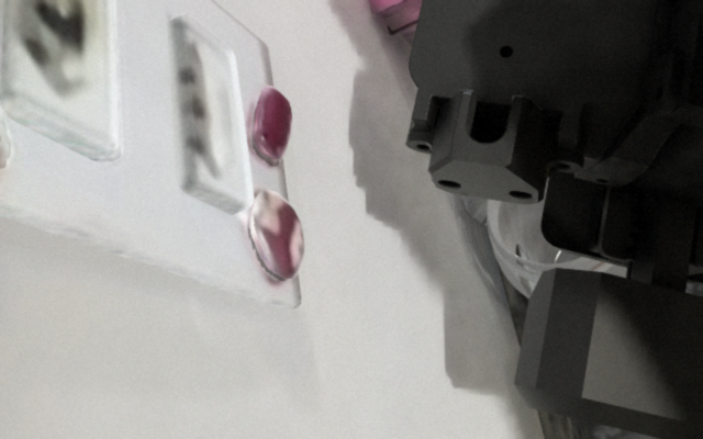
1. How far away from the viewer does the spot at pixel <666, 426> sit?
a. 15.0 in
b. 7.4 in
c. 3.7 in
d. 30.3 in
b
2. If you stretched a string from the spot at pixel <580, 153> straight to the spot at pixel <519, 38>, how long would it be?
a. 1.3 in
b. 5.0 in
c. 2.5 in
a
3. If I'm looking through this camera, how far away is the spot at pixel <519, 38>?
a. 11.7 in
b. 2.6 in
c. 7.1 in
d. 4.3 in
c
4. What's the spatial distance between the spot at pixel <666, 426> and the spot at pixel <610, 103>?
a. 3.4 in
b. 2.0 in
a
